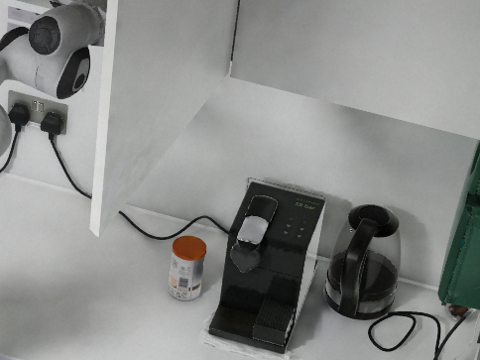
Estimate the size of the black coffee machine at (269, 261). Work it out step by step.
True size ≈ 35.2 cm
Opposite edges: (248, 345), (288, 190)
Size in the image = sqrt((288 - 248)^2 + (345 - 190)^2) = 160 px
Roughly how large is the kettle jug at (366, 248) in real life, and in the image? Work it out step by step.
True size ≈ 24.6 cm
Opposite edges: (356, 312), (374, 204)
Size in the image = sqrt((374 - 356)^2 + (312 - 204)^2) = 109 px
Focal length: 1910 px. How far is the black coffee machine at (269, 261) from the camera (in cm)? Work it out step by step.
Distance = focal length * true size / size in the image = 1910 * 35.2 / 160 = 420.2 cm
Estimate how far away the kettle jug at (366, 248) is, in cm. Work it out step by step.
Distance = focal length * true size / size in the image = 1910 * 24.6 / 109 = 431.1 cm
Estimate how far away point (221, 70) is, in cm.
381.3
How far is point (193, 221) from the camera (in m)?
4.384
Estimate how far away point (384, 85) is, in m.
3.758
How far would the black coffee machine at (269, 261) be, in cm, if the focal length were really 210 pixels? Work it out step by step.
Distance = focal length * true size / size in the image = 210 * 35.2 / 160 = 46.2 cm
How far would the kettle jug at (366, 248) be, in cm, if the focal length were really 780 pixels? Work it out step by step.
Distance = focal length * true size / size in the image = 780 * 24.6 / 109 = 176.0 cm
